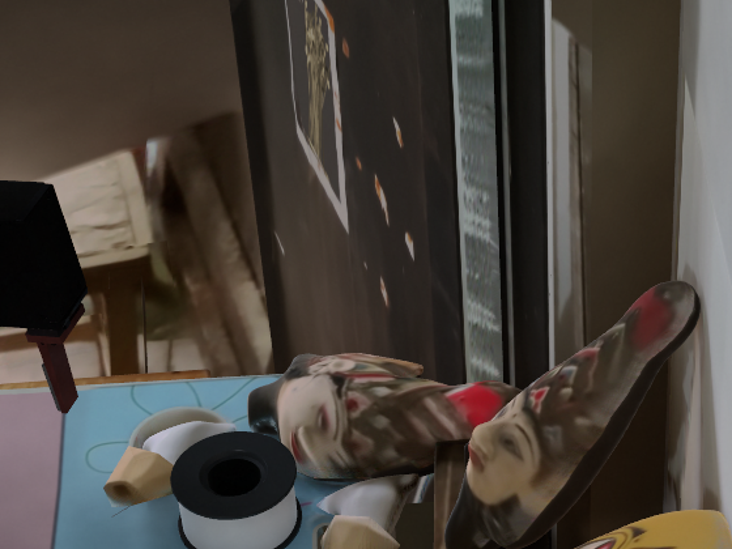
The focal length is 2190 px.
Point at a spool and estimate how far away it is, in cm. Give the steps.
Location: (208, 482)
Edges: (179, 507), (293, 488)
Size in the image = √((293 - 179)² + (507 - 488)²) = 116 px
Real size ≈ 8.0 cm
Depth = focal length · real size / size in the image = 2190 · 8.0 / 116 = 151.0 cm
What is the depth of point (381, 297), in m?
1.82
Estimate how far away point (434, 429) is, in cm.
151.0
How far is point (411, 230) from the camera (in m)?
1.68
